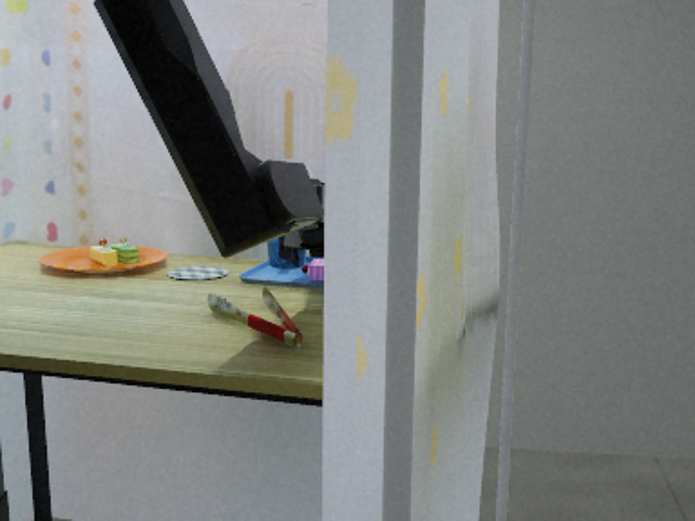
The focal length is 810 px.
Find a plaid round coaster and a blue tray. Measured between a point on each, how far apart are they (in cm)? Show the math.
Plaid round coaster: at (203, 270), depth ≈ 150.4 cm
Blue tray: at (256, 275), depth ≈ 147.5 cm
Gap across the image ≈ 10.3 cm
Depth gap = 150.4 − 147.5 = 2.9 cm
Straight-line distance = √(gap across the image² + depth gap²) = √(10.3² + 2.9²) = 10.7 cm
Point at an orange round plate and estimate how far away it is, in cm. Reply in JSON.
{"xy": [78, 263], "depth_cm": 153.1}
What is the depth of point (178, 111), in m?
0.945
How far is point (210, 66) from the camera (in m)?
0.982
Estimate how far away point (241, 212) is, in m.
0.971
